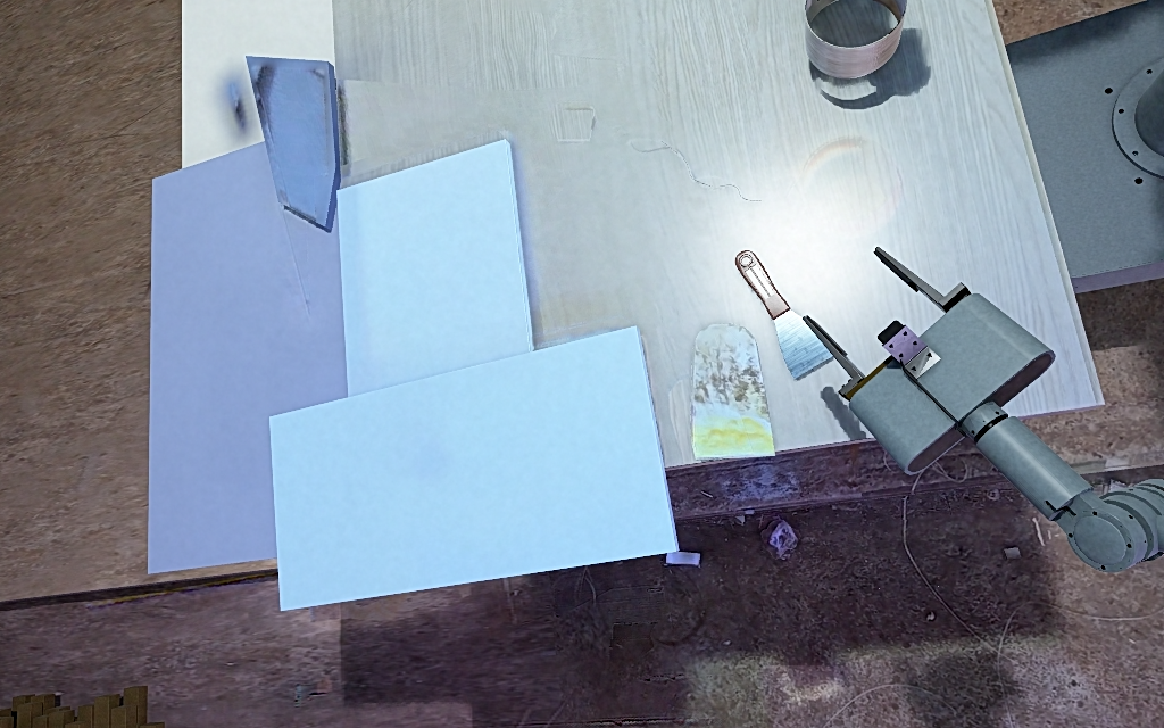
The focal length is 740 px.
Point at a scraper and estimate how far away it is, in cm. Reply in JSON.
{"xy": [808, 353], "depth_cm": 90.9}
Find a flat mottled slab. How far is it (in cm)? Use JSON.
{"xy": [716, 421], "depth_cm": 93.6}
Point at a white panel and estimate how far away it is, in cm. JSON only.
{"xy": [371, 524], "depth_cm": 104.1}
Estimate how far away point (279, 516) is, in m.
1.096
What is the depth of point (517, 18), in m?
1.148
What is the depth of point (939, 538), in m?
1.772
